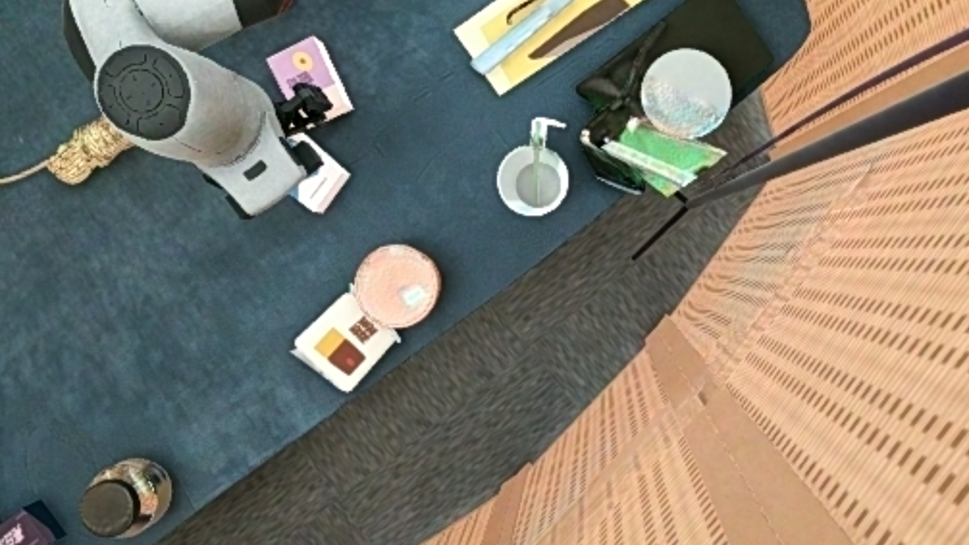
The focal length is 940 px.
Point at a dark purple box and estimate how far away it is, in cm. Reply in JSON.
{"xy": [12, 538], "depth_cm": 108.9}
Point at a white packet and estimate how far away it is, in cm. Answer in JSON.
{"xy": [345, 341], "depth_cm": 109.8}
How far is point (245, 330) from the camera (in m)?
1.124
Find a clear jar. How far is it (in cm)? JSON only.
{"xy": [147, 482], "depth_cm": 105.9}
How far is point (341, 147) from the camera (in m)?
1.122
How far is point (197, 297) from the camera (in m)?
1.126
